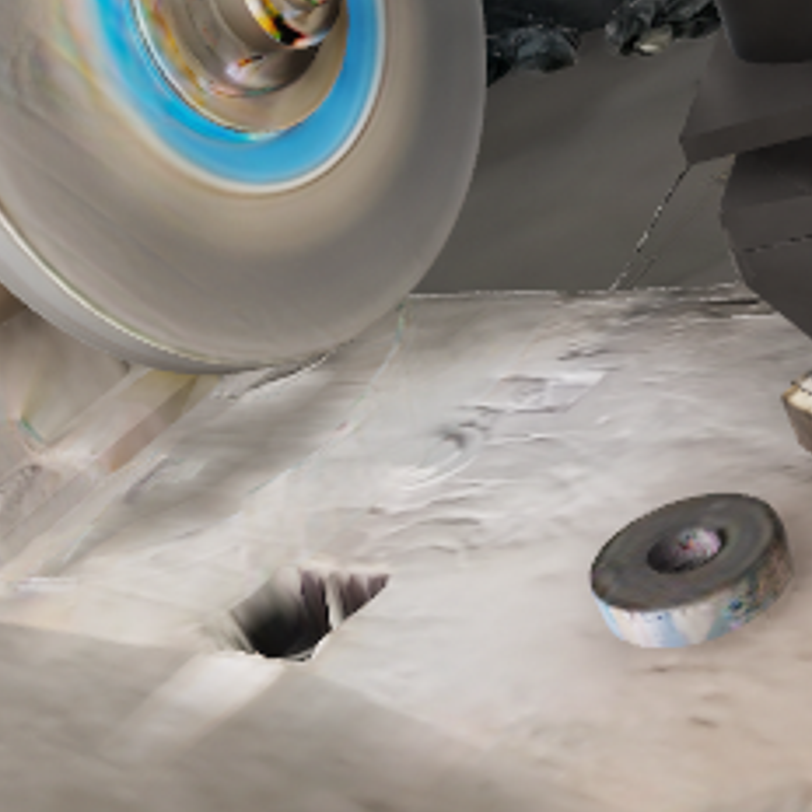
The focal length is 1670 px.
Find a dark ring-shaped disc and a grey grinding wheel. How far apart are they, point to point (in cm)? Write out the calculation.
Dark ring-shaped disc: at (670, 554), depth ≈ 39.8 cm
Grey grinding wheel: at (96, 5), depth ≈ 42.4 cm
Gap in the image plane ≈ 19.5 cm
Depth gap = 42.4 - 39.8 = 2.6 cm
Straight-line distance = sqrt(gap in the image plane^2 + depth gap^2) = sqrt(19.5^2 + 2.6^2) = 19.7 cm
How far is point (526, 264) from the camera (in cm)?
198.0
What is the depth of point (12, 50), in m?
0.406
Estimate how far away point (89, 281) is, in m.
0.416
